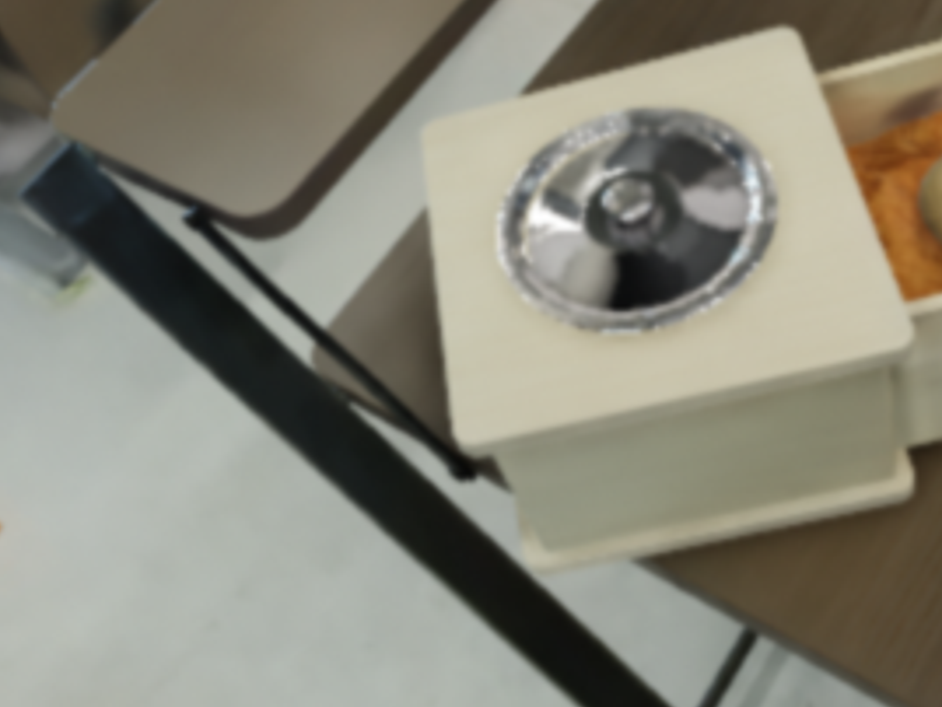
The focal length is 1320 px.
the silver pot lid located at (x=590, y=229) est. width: 3.9 inches
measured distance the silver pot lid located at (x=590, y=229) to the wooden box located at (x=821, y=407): 3.9 inches
